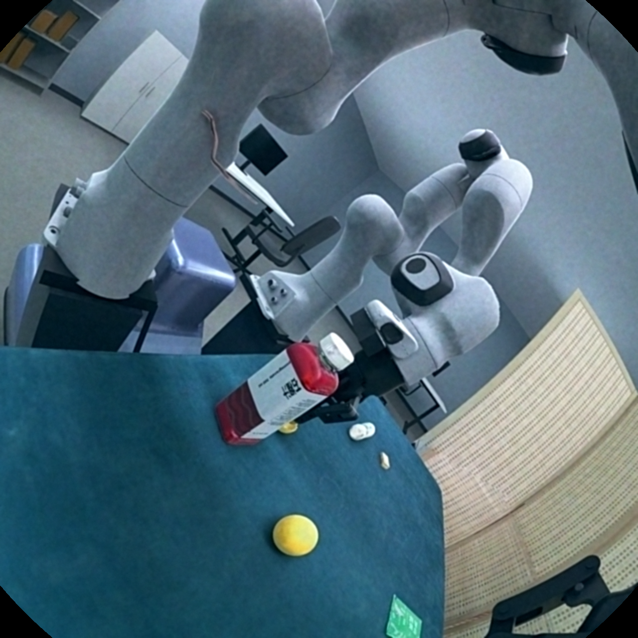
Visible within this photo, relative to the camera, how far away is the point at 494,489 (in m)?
0.900

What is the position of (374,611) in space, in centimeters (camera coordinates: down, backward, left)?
(42.0, -25.2, -8.0)

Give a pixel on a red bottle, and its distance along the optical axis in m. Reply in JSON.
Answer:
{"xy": [261, 412], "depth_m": 0.302}

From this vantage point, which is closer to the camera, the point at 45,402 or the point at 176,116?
the point at 45,402

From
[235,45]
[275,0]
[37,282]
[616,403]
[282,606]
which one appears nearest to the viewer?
[275,0]

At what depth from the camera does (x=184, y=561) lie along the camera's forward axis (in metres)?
0.164

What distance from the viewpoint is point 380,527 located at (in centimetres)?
44.0

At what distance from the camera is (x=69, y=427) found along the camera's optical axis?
0.539 feet

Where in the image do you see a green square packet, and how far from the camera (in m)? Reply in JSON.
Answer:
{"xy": [397, 621], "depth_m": 0.249}

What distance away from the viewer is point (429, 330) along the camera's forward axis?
356 mm

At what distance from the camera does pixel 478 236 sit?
458 mm

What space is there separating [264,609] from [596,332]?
4.635ft

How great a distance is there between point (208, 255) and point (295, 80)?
1.421ft

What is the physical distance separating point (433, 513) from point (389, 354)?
2.259 ft

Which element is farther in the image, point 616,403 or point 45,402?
point 616,403

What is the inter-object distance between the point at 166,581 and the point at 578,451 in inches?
56.43

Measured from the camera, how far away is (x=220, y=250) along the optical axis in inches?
25.48

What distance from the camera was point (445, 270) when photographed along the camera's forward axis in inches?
15.14

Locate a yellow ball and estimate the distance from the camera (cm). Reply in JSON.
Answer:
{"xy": [295, 528], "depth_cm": 24.9}

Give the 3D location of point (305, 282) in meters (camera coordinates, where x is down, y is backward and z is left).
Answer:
(-0.088, -0.682, 0.033)
